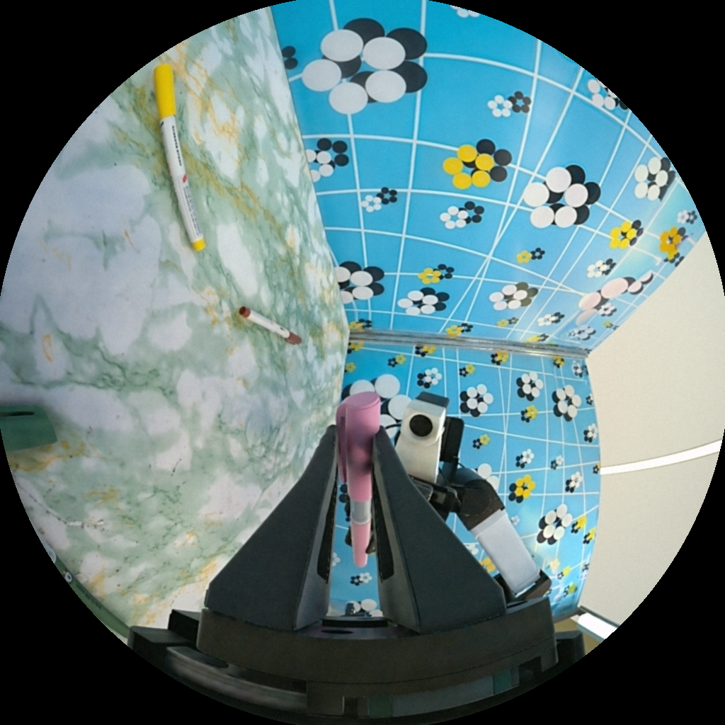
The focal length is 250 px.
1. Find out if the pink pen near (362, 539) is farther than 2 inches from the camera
Yes.
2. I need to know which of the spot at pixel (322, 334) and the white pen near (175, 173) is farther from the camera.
The spot at pixel (322, 334).
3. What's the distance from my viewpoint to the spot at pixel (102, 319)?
3.1 inches.
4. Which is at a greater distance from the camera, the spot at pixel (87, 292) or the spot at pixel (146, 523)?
The spot at pixel (146, 523).
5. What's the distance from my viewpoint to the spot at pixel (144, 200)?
3.4 inches.
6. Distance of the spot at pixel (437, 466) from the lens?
8.6 inches.
